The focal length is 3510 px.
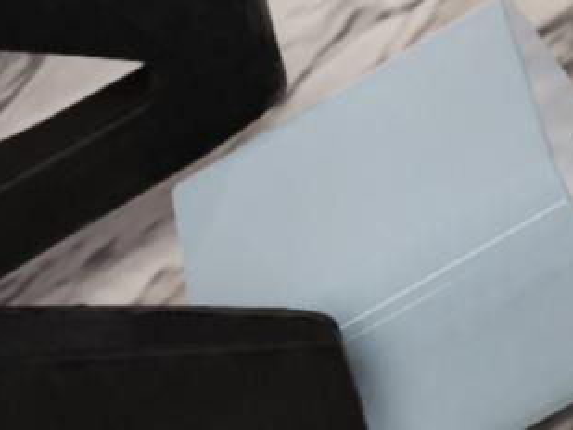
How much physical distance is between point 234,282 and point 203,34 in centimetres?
4.3

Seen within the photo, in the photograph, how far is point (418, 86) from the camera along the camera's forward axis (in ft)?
1.197

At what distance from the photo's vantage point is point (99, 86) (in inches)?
17.98

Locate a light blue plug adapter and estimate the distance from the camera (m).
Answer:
[373,201], 0.355 m

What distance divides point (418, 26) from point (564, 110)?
61 millimetres

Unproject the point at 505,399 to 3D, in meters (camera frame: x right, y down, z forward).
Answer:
(0.022, 0.018, 0.352)

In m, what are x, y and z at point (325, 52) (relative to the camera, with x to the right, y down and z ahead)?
(0.005, -0.020, 0.432)

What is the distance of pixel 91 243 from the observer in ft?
1.415

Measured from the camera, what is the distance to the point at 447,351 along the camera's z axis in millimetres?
347

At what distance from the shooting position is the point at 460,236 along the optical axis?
0.344m

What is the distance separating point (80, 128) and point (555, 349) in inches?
3.00

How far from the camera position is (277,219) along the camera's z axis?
36.2cm

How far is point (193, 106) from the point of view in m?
0.397

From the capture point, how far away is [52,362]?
12.98 inches
